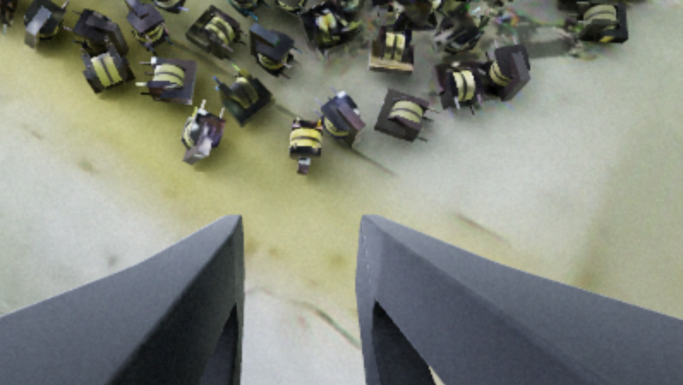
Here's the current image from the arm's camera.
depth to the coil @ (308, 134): 163 millimetres
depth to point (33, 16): 164 millimetres
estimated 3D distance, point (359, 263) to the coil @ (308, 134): 88 millimetres
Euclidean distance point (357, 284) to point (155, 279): 47 millimetres
